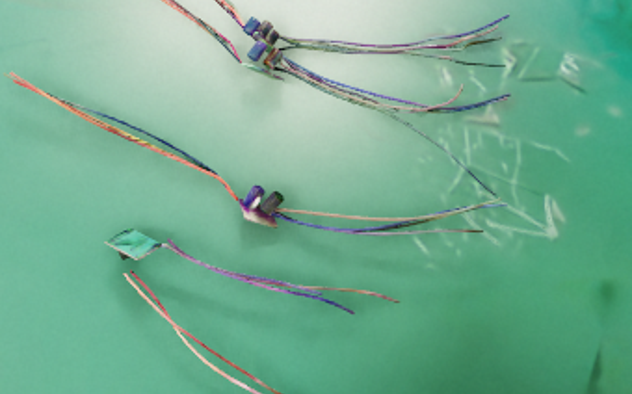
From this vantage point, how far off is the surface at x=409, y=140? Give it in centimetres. 43.3 centimetres
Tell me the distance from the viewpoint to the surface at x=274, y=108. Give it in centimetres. 43.5 centimetres
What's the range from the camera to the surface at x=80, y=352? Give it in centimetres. 36.2 centimetres
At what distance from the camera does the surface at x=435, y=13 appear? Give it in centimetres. 47.9 centimetres
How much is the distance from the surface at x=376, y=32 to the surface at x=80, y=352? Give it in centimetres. 24.3 centimetres
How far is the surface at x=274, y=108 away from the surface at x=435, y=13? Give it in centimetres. 12.2 centimetres
